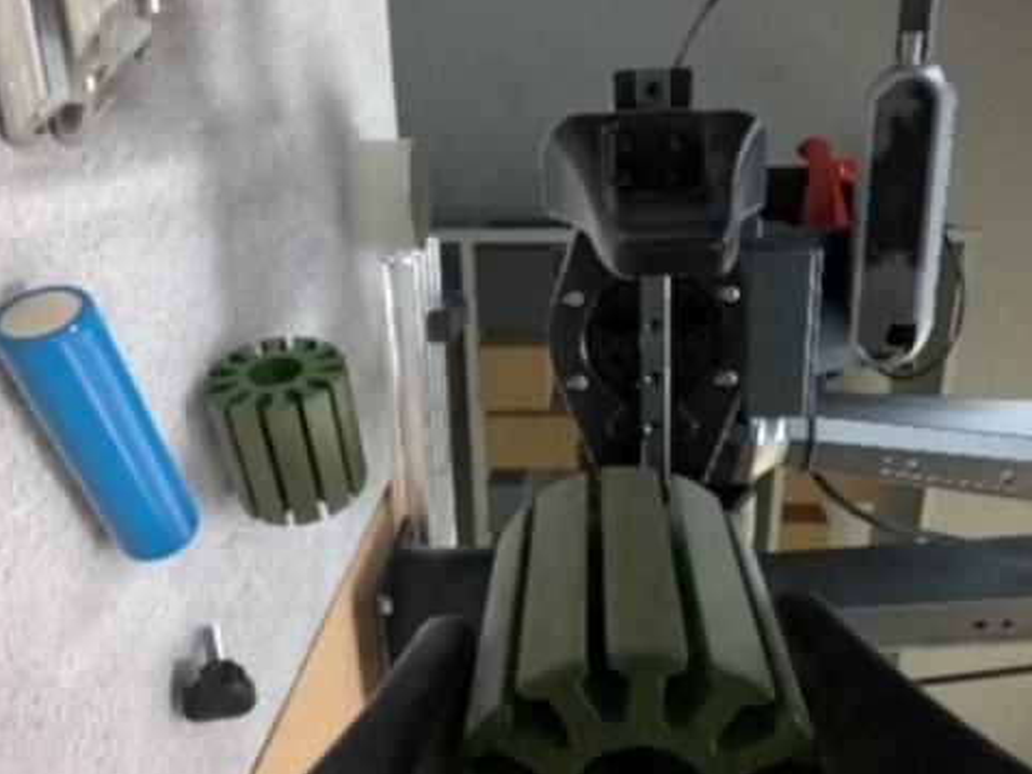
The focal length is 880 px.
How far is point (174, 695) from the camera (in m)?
0.235
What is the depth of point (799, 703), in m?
0.094
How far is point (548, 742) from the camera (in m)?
0.092
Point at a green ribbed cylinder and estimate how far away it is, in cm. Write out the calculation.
Pixel: (667, 688)
Opposite edges: (458, 758), (785, 650)
Apparent span = sqrt((785 - 458)**2 + (758 - 650)**2) = 344 px
True span ~ 3.8 cm
Distance from the camera = focal length * true span / apparent span = 880 * 3.8 / 344 = 9.7 cm
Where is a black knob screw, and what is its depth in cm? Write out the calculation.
Pixel: (236, 697)
Opposite edges: (208, 627), (221, 719)
Apparent span = sqrt((221 - 208)**2 + (719 - 627)**2) = 93 px
True span ~ 2.6 cm
Distance from the camera = focal length * true span / apparent span = 880 * 2.6 / 93 = 24.6 cm
